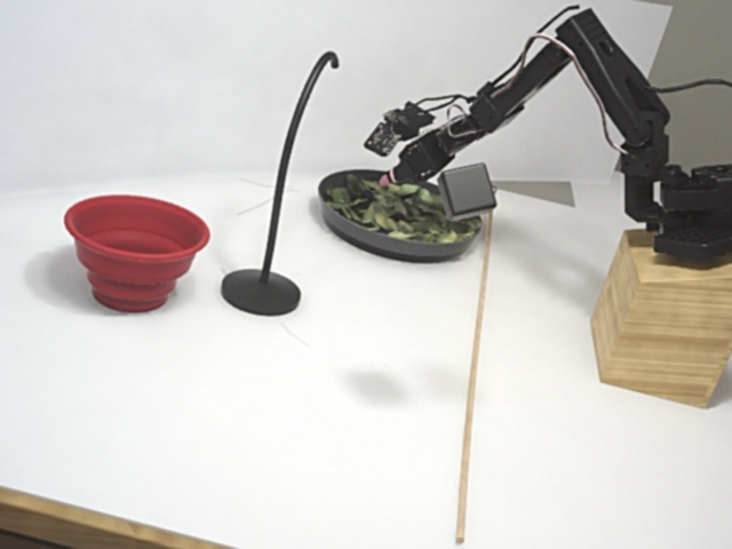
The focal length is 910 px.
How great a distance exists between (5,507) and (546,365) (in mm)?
547

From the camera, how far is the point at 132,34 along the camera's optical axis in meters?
1.03

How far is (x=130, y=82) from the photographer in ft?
3.49

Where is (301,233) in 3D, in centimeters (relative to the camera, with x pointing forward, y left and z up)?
(110.9, 7.9, 4.9)

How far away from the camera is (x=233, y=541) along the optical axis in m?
0.64

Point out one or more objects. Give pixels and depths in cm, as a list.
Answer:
- red ribbed cup (119, 243): 91.6 cm
- wooden stick (460, 520): 70.1 cm

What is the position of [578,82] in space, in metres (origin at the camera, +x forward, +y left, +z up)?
(1.398, -0.327, 0.295)

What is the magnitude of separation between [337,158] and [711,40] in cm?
98.4

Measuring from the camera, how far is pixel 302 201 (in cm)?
119.4

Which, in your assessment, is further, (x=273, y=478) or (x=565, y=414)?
(x=565, y=414)

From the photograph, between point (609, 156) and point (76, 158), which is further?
point (609, 156)

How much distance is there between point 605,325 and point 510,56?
1.650 feet

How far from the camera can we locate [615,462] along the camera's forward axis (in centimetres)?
82.7

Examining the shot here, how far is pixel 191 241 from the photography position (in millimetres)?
906

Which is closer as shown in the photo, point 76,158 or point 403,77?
point 76,158

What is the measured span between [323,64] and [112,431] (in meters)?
0.40

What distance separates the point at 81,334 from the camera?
0.83 metres

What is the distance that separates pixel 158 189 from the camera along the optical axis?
113.3 cm
